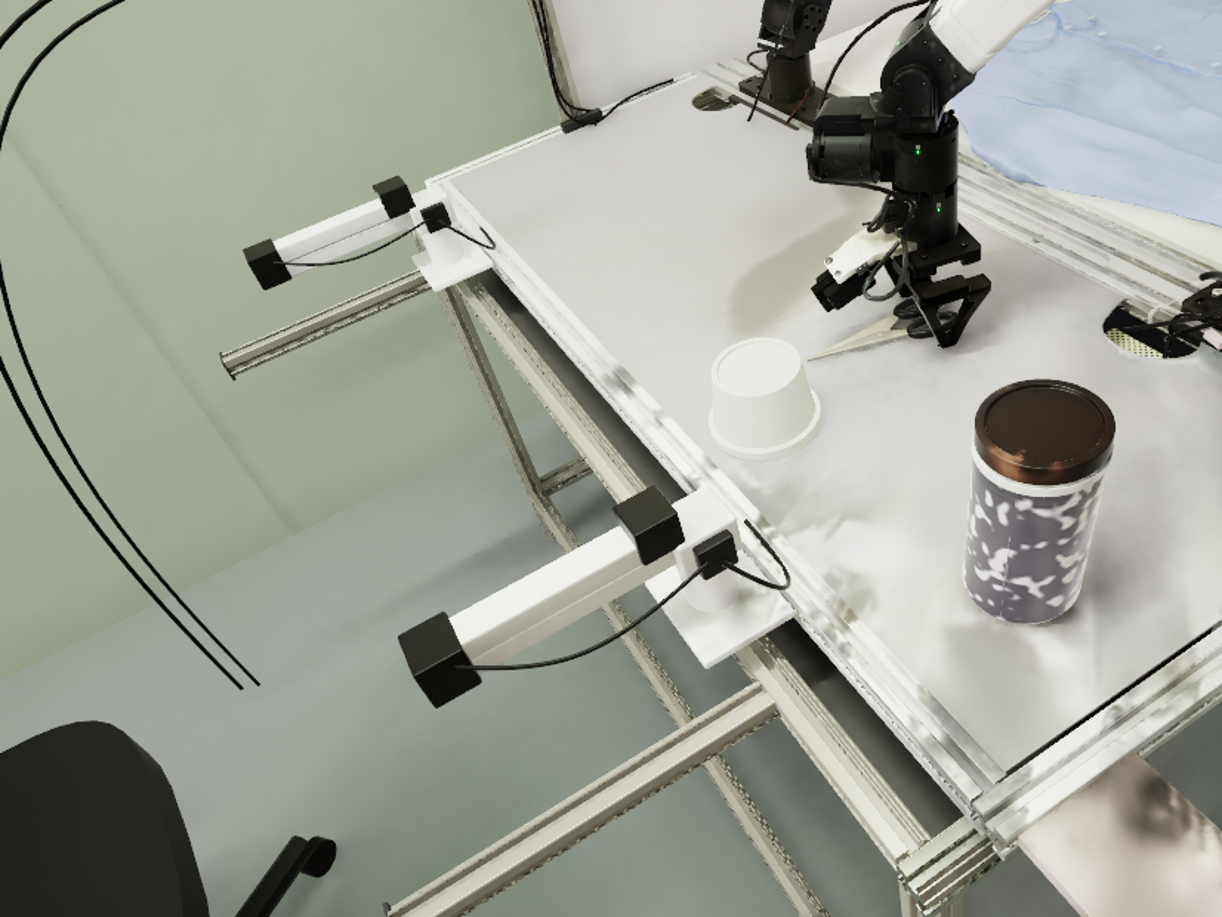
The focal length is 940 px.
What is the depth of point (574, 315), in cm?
106.0
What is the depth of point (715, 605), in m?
0.710
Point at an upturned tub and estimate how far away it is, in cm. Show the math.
Position in the image: (758, 423)
Opposite edges: (764, 337), (764, 459)
Apparent span = 459 - 337 = 122 px
True span: about 11.3 cm
Distance = focal length * true span / apparent span = 940 * 11.3 / 122 = 87.1 cm
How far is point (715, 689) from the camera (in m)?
1.574
